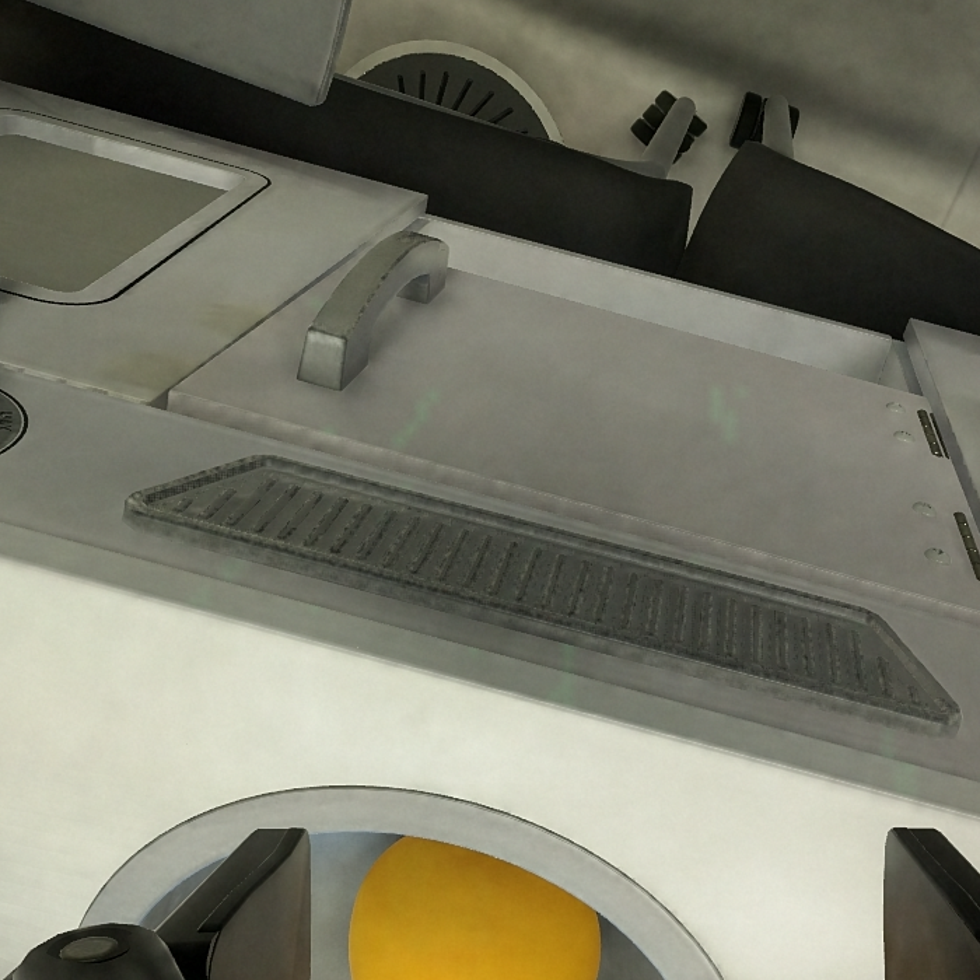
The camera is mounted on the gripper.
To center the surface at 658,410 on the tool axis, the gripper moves 15 mm to the right and 70 mm up.
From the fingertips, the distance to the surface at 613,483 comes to 192 mm.
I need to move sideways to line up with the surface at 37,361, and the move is 158 mm to the left.
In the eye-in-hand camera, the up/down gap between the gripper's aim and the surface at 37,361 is 81 mm up.
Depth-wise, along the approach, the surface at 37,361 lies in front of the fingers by 173 mm.
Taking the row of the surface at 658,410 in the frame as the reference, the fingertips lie below it.
